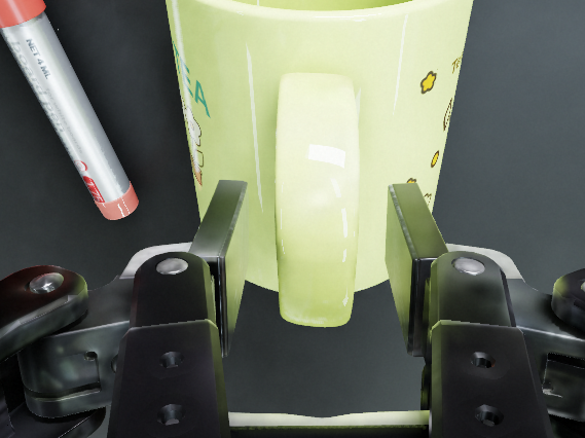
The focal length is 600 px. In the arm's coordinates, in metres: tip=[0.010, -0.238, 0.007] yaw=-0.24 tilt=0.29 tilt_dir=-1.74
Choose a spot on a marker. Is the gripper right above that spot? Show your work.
Marker: pixel (72, 131)
Going straight down, the gripper lands at: (314, 177)
Offset right in the image ≈ -0.090 m
Offset up in the image ≈ -0.029 m (measured in the arm's xy plane; from this camera angle, the point appears above the landing spot)
Image right, in the arm's axes = (cos(yaw), sin(yaw)) = (cos(-0.24), sin(-0.24)) = (0.971, -0.238)
Image up, in the arm's axes = (-sin(yaw), cos(yaw)) = (0.238, 0.971)
Move = offset right × image right + offset up × image up = -0.090 × (0.971, -0.238) + (-0.029) × (0.238, 0.971) = (-0.094, -0.007) m
New position = tip + move = (0.010, -0.238) + (-0.094, -0.007) = (-0.084, -0.245) m
Length of the move = √((-0.094)² + (-0.007)²) = 0.094 m
Lined up (within 0.02 m)? 0.094 ≥ 0.02, so no
